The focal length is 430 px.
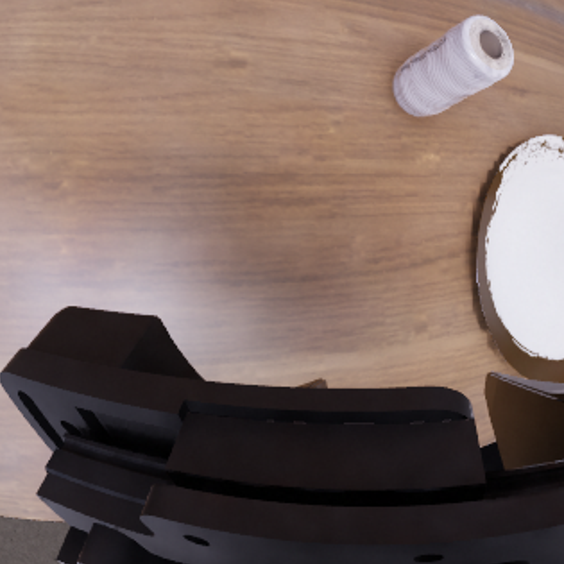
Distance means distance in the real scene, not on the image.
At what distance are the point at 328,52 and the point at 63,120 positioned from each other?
0.684 ft

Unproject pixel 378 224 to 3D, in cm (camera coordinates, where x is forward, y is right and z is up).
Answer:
(32.1, 7.4, 4.3)

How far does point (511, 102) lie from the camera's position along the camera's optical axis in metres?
0.356

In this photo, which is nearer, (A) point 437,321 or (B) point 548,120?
(A) point 437,321

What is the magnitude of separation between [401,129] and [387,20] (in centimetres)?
10.3

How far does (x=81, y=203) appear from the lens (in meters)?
0.265

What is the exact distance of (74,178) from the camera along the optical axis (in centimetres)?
26.3

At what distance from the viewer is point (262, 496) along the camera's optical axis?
1.50 inches

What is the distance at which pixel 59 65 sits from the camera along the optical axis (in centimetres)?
25.3

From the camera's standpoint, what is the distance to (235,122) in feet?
0.948

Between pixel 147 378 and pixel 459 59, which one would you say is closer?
pixel 147 378

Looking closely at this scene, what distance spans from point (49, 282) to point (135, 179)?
90mm

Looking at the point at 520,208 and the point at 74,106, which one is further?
the point at 520,208

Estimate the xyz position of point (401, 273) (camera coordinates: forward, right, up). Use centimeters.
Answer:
(32.8, 9.3, 0.6)

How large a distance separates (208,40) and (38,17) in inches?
5.37

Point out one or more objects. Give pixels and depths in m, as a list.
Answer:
- white thread spool (457, 58): 0.235 m

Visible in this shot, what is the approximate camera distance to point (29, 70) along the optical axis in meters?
0.247

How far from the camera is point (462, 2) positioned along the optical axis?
33.7 cm
